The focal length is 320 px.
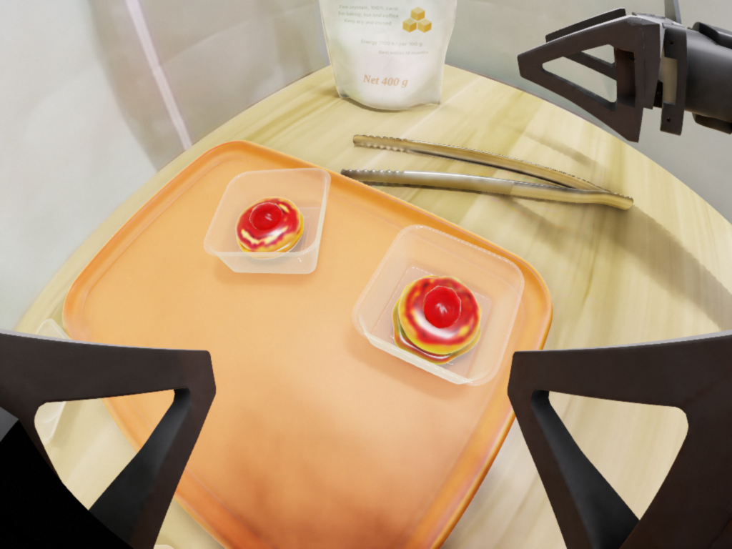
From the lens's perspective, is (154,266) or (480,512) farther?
(154,266)

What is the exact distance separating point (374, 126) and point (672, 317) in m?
0.301

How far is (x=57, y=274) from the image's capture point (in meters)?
0.196

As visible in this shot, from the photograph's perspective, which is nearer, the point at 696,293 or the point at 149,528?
the point at 149,528

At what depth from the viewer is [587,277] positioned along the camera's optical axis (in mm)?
179

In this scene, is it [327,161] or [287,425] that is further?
[327,161]

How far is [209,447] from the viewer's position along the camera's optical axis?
0.428ft

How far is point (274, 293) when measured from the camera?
0.583 ft

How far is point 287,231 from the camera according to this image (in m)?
0.180

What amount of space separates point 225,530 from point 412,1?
384mm

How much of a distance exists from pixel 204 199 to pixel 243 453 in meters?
0.188

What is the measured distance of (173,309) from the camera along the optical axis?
6.82 inches

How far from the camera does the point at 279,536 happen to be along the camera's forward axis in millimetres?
108

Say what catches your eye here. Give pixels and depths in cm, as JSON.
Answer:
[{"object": "round red pastry", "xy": [449, 306], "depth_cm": 14.2}]

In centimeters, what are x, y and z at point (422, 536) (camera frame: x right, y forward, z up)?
(2.5, 10.4, -11.5)

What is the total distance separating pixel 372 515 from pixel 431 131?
289 mm

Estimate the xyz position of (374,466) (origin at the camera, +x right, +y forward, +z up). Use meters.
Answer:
(0.004, 0.127, -0.088)

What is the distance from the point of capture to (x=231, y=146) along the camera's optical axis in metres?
0.247
